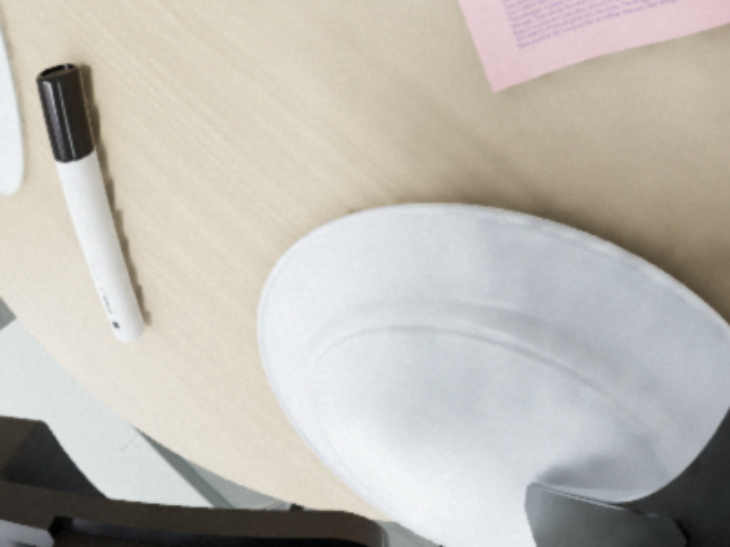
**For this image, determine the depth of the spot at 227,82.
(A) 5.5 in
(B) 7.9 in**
(A)

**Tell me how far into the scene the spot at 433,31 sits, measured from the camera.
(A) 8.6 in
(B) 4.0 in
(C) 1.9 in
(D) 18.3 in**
(B)

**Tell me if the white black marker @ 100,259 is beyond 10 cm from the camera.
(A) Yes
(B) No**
(A)

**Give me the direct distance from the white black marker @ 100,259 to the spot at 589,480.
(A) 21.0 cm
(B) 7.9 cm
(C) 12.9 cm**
(A)

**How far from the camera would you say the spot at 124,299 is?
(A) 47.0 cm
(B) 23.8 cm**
(B)

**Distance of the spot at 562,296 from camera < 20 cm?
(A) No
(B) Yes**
(B)

